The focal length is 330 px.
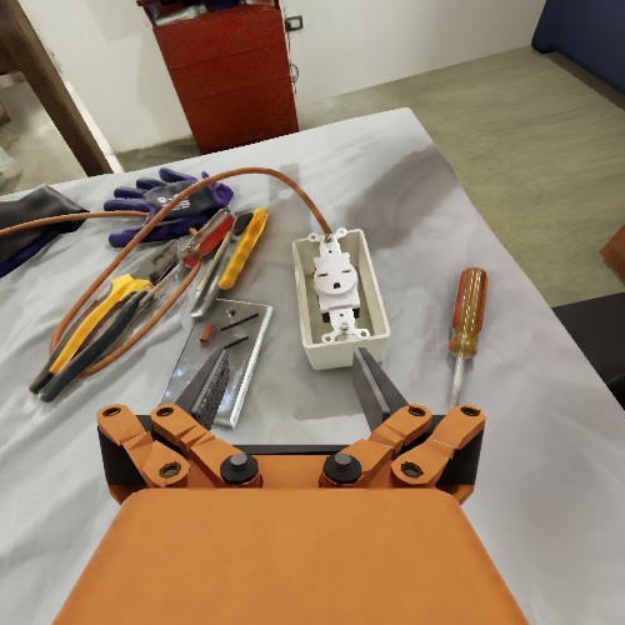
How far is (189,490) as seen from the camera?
0.078 meters

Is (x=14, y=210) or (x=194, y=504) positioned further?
(x=14, y=210)

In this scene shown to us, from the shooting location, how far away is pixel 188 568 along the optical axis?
61 millimetres

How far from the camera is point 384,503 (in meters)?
0.078

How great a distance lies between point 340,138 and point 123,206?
296mm

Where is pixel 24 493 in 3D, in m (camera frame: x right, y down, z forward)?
(-0.227, 0.141, 0.245)

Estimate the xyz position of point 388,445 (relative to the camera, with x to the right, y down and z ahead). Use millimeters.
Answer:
(23, 41, 105)

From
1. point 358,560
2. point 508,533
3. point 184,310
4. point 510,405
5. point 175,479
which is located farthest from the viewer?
point 184,310

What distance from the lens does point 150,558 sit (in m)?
0.062

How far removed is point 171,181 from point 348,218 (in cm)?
24.8

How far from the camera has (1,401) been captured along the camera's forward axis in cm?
28.7

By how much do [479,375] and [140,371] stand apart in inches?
11.11

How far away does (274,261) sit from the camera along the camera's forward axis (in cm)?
33.6

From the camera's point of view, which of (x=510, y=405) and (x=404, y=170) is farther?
(x=404, y=170)

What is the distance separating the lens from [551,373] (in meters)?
0.253

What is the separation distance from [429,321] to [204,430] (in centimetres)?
22.3

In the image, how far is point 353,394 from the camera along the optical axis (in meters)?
0.259
